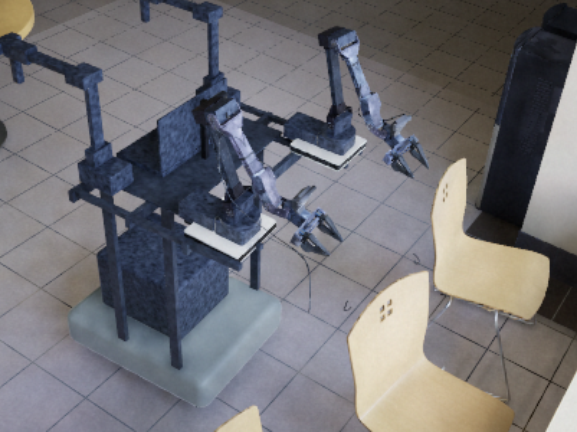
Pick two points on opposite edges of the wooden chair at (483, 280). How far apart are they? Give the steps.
Real size ≈ 48.7 cm
Edge pixels: (433, 278), (548, 283)
Apparent size = √((548 − 433)² + (283 − 278)²) = 115 px
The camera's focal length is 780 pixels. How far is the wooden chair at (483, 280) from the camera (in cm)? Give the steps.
Distance = focal length × real size ÷ apparent size = 780 × 48.7 ÷ 115 = 330.3 cm
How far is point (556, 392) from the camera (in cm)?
331.0
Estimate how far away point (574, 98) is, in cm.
333.2
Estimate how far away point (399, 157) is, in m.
2.540
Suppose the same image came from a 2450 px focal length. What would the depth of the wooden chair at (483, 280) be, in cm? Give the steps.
Distance = focal length × real size ÷ apparent size = 2450 × 48.7 ÷ 115 = 1037.5 cm
